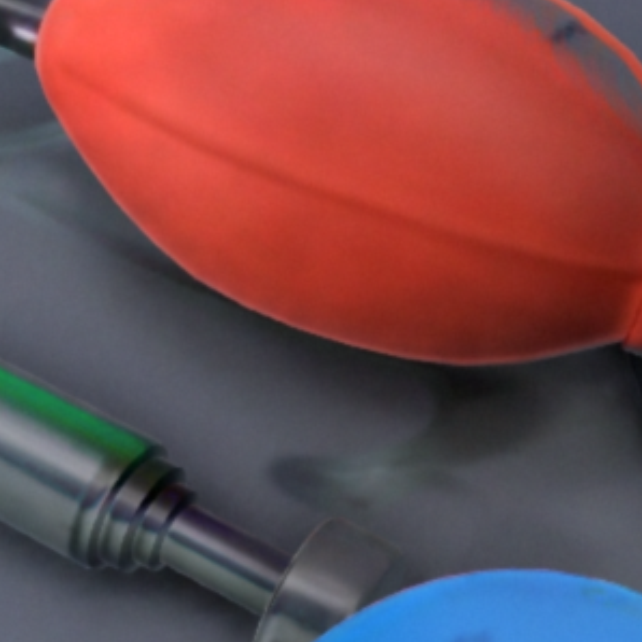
Q1. how far away is the red rubber air blower near x=255, y=143 from the camera in this shot
A1. 17.2 cm

Q2. The spot at x=565, y=511 vs the spot at x=347, y=257: is the first one nearer the camera? Write 1 for yes and 0 for no.
A2. 0

Q3. What's the z-distance of the spot at x=72, y=108 from the camera?
A3. 19.1 cm

Q4. Now determine: the spot at x=464, y=322 or the spot at x=171, y=354, which is farther from the camera?
A4. the spot at x=171, y=354

Q5. Range to the spot at x=612, y=158?
A5. 17.2 cm

Q6. What's the camera depth reading for the spot at x=302, y=304?
A6. 18.4 cm

